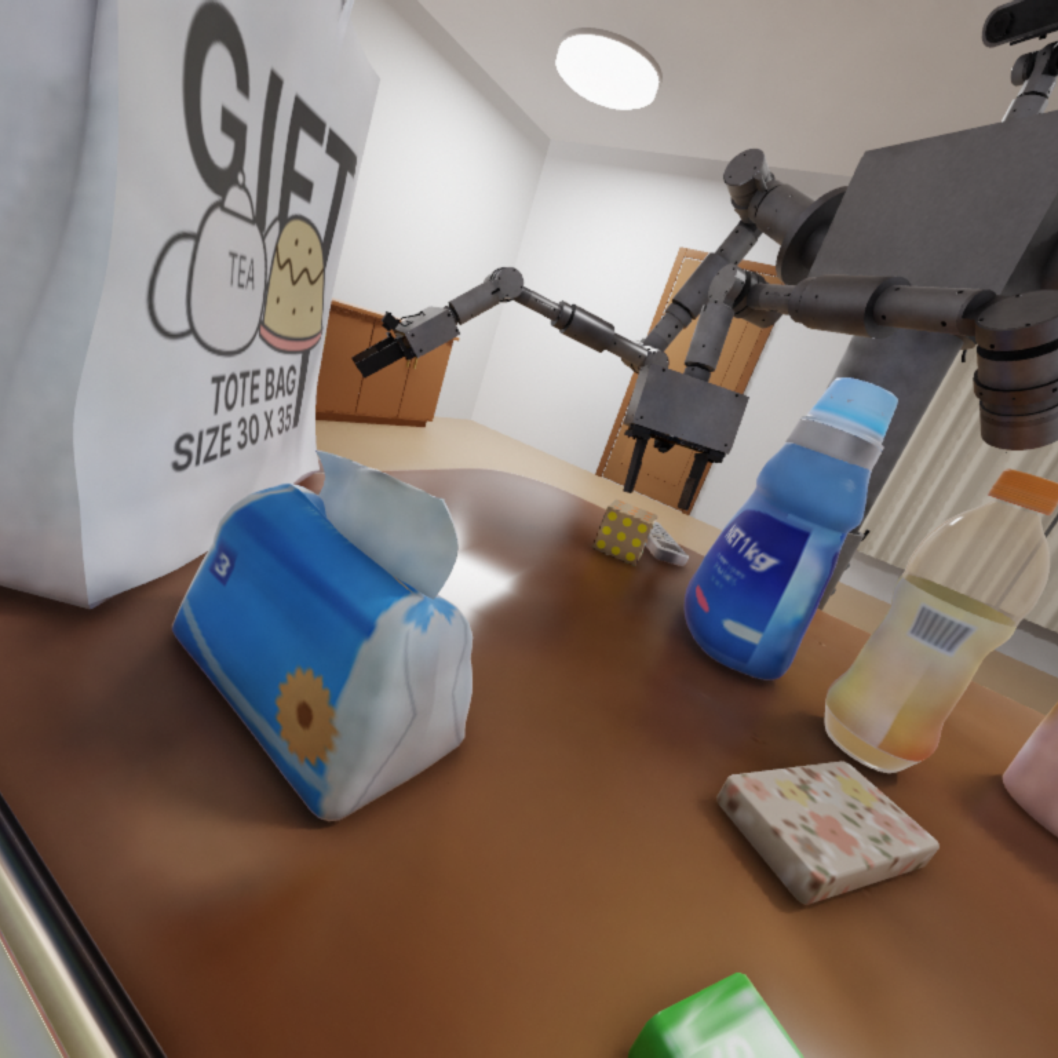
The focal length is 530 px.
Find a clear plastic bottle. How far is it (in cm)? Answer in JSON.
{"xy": [929, 672], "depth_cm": 34.1}
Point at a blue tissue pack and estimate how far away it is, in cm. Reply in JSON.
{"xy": [298, 661], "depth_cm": 22.2}
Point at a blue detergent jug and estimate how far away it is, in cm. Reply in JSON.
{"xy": [748, 604], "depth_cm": 42.3}
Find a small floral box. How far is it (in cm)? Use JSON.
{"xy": [825, 830], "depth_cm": 26.9}
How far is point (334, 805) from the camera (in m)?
0.20
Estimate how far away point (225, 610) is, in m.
0.25
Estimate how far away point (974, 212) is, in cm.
65.7
